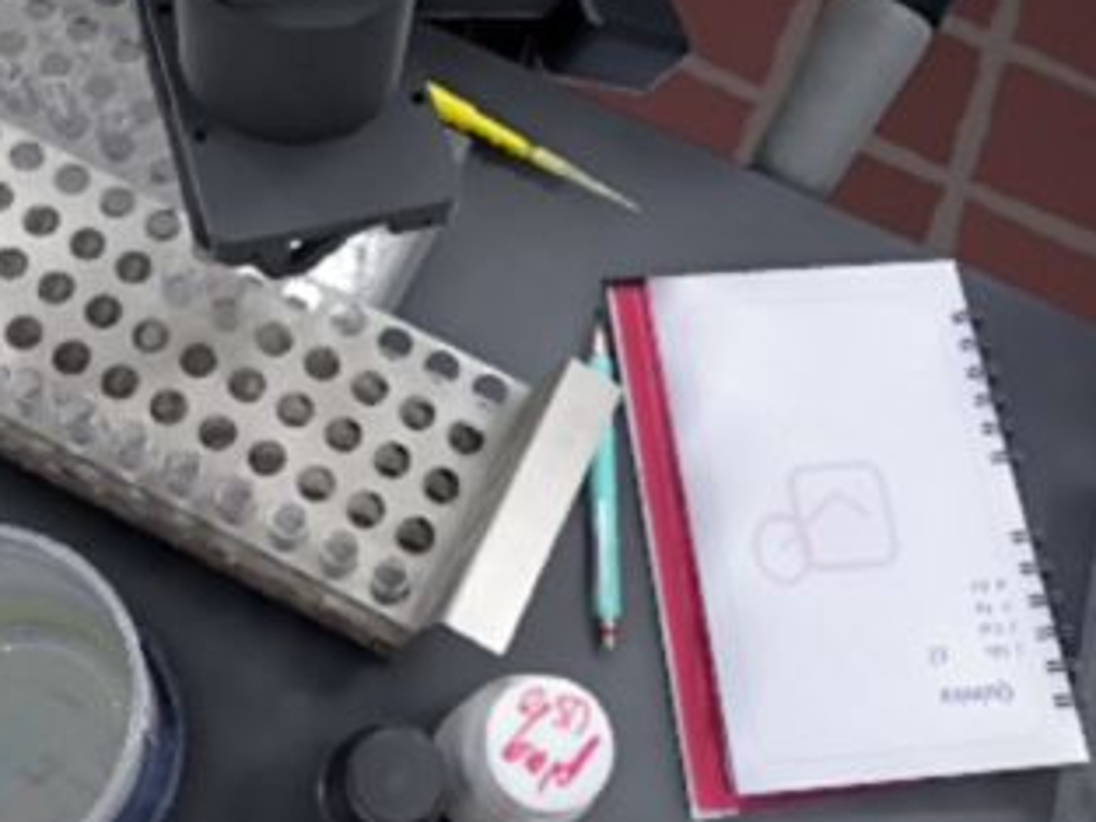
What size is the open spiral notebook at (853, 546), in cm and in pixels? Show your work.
Real size ≈ 20.5 cm
Edges: (809, 269), (892, 786)
Apparent size = √((892 − 809)² + (786 − 269)²) = 524 px
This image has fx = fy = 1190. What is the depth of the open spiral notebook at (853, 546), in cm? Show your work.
Distance from the camera = focal length × real size / apparent size = 1190 × 20.5 / 524 = 46.6 cm
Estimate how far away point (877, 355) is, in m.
0.487
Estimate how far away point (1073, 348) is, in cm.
52.7
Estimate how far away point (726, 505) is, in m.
0.458
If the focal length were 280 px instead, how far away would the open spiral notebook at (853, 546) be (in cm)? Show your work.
Distance from the camera = focal length × real size / apparent size = 280 × 20.5 / 524 = 11.0 cm
